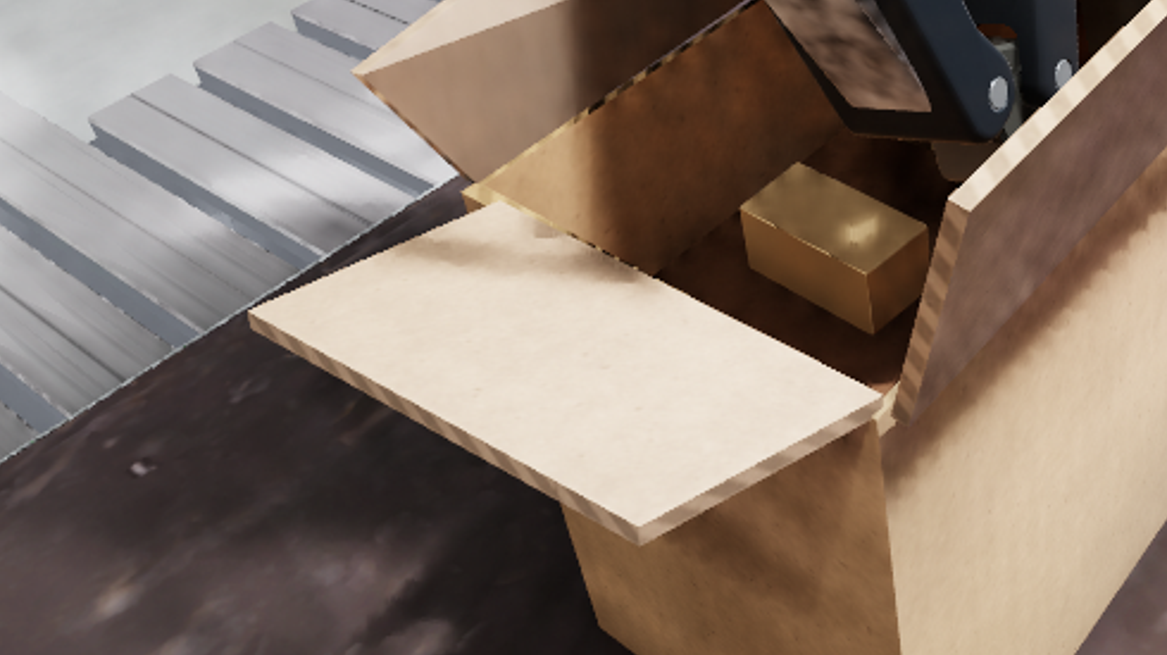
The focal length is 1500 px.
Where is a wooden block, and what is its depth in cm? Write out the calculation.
Position in the image: (820, 213)
Edges: (807, 298), (860, 193)
Size in pixels = √((860 - 807)² + (298 - 193)²) = 118 px
True size ≈ 2.3 cm
Distance = focal length × true size / size in pixels = 1500 × 2.3 / 118 = 29.2 cm
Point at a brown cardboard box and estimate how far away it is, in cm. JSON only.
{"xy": [1103, 272], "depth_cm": 25.7}
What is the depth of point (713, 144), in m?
0.303
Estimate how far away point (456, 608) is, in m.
0.349
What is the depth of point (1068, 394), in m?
0.263
